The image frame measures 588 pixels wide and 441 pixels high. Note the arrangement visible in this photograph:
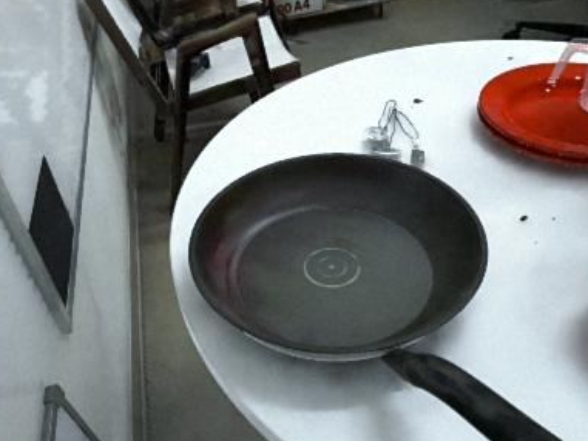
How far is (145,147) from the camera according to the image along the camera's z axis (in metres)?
2.254

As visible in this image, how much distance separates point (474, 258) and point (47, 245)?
0.590 metres

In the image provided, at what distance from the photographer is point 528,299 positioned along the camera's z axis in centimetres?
60.8

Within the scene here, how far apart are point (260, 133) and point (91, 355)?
1.666 feet

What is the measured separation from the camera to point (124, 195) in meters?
1.766

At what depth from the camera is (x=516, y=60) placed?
1021mm

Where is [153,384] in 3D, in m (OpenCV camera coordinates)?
(-0.364, 0.426, 1.382)

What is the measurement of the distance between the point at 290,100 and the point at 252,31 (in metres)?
0.710

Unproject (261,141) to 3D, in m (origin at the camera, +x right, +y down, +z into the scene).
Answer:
(-0.053, -0.123, 0.874)

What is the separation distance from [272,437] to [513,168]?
497mm

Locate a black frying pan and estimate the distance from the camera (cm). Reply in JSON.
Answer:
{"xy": [377, 261], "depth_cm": 65.5}

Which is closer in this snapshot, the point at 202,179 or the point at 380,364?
the point at 380,364

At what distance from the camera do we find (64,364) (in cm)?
80.5

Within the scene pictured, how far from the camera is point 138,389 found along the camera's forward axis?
1340mm

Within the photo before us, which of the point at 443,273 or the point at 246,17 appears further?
the point at 246,17

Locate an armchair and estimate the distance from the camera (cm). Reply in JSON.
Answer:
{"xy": [247, 37], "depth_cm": 159.4}

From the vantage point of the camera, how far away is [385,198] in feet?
2.365

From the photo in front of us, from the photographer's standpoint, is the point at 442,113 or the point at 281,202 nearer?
the point at 281,202

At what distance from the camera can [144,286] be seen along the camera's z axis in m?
1.653
